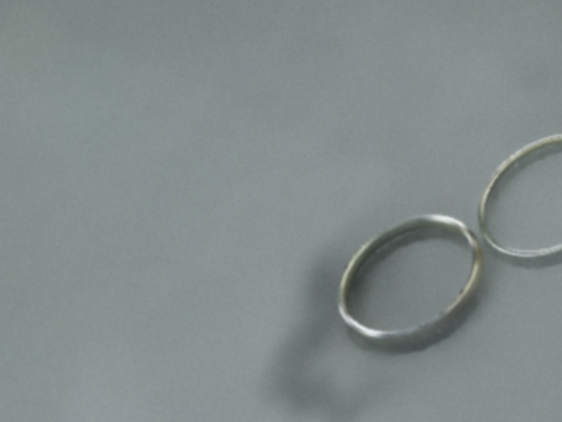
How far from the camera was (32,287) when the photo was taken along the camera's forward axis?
54.9cm

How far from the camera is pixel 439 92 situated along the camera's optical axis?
0.540 meters

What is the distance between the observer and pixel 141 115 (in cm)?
56.2

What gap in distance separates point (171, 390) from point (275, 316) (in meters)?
0.016

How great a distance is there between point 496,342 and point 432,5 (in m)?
0.063

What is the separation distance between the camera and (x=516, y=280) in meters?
0.512

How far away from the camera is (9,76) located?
0.580m

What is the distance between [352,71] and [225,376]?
0.166ft

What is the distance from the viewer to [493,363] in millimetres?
504

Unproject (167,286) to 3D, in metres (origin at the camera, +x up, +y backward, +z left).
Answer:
(-0.010, -0.538, 0.015)

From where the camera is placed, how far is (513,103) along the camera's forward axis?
1.746ft

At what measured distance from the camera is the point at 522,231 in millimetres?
517

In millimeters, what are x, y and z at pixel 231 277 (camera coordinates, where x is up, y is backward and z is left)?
(-9, -534, 7)
